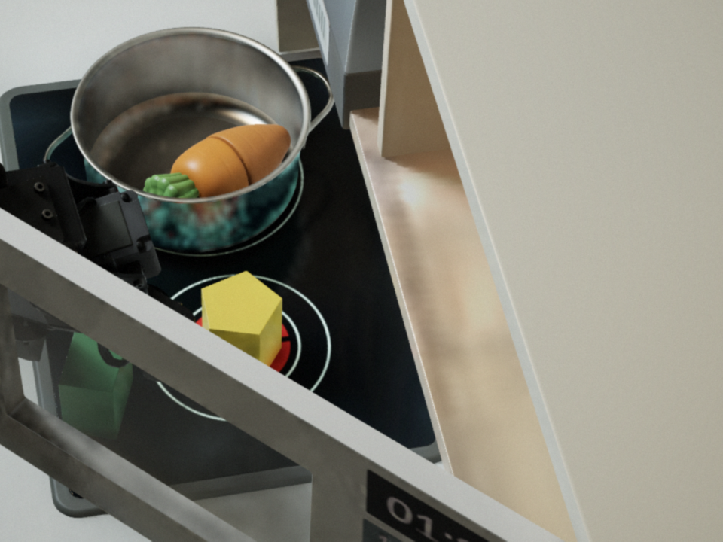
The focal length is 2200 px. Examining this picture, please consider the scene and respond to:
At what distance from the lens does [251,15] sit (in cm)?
124.1

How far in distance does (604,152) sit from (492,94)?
3.9 centimetres

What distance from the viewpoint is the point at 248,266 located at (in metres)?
1.12

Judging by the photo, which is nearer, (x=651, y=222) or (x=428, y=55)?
(x=651, y=222)

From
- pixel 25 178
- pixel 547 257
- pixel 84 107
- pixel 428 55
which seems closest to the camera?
pixel 547 257

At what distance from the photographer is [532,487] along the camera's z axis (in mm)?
732

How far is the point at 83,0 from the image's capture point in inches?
48.93

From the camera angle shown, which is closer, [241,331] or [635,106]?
[635,106]

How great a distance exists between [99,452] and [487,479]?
0.13 meters

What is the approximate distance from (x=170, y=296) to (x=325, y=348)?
0.276ft

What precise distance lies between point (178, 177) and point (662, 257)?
0.52 metres

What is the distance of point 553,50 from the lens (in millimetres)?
670

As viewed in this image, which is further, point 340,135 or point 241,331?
point 340,135

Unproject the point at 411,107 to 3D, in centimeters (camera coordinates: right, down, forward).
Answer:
(1.8, -6.0, 80.3)

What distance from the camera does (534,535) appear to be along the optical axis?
57.5 cm

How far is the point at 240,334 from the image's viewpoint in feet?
3.43

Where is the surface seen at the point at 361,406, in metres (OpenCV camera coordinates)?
(0.000, 0.066, 1.069)

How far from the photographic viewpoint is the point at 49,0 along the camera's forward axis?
4.074 feet

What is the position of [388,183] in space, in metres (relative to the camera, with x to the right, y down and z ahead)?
(0.010, -0.032, 0.813)

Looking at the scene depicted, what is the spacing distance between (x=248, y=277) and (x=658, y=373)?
49.1 cm

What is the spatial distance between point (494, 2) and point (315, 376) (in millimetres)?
425

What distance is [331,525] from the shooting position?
24.74 inches

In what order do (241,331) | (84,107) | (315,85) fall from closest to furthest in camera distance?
(241,331), (84,107), (315,85)
